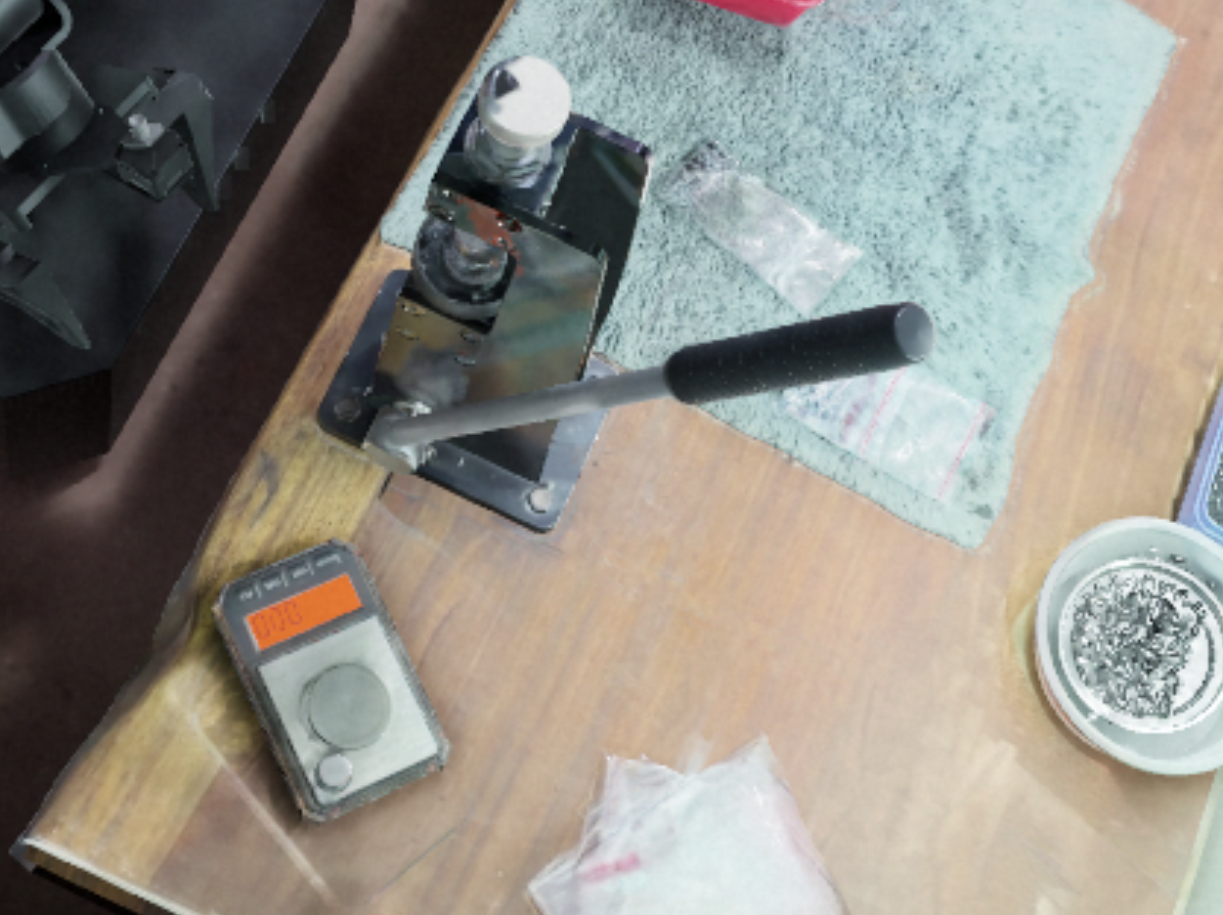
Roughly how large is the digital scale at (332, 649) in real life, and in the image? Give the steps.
Physical size: about 13.7 cm
Opposite edges: (275, 563), (382, 794)
Apparent size = sqrt((382 - 275)^2 + (794 - 563)^2) = 255 px
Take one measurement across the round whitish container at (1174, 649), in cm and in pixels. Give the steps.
Physical size: about 9.9 cm
Opposite edges: (1146, 560), (1146, 732)
Apparent size = 732 - 560 = 172 px
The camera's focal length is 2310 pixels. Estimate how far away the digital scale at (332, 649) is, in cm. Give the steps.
Distance from the camera = focal length * physical size / apparent size = 2310 * 13.7 / 255 = 124.1 cm
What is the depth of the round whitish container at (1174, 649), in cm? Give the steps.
Distance from the camera = focal length * physical size / apparent size = 2310 * 9.9 / 172 = 133.0 cm
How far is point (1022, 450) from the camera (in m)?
1.387
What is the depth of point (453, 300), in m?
1.155
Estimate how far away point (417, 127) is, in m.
2.247
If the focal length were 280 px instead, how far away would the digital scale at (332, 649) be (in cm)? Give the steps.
Distance from the camera = focal length * physical size / apparent size = 280 * 13.7 / 255 = 15.0 cm
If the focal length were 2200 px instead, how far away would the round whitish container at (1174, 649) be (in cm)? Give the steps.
Distance from the camera = focal length * physical size / apparent size = 2200 * 9.9 / 172 = 126.6 cm
